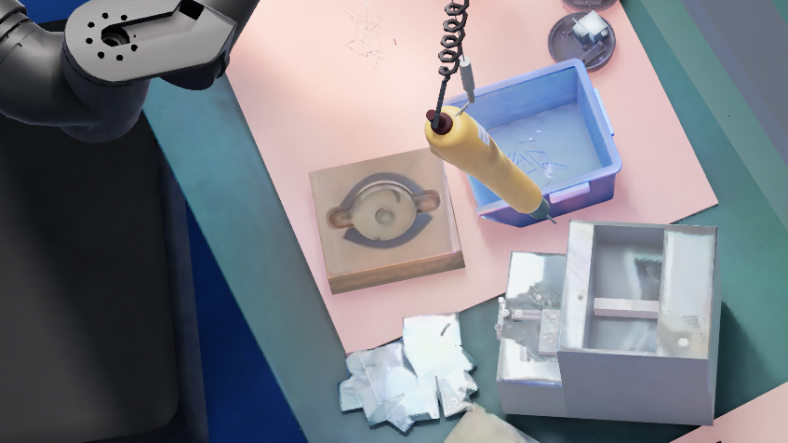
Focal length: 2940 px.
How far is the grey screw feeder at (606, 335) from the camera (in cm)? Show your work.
Actual size ≈ 18.1 cm
Edges: (602, 419), (613, 221)
Size in the image = √((613 − 602)² + (419 − 221)²) = 198 px
Depth = focal length × actual size ÷ size in the image = 2940 × 18.1 ÷ 198 = 268.8 cm
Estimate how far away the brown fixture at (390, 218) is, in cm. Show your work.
Actual size ≈ 12.5 cm
Edges: (319, 233), (452, 206)
Size in the image = √((452 − 319)² + (233 − 206)²) = 136 px
Depth = focal length × actual size ÷ size in the image = 2940 × 12.5 ÷ 136 = 270.2 cm
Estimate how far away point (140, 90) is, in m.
2.356
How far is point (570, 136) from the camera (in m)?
2.736
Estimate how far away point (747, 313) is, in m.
2.626
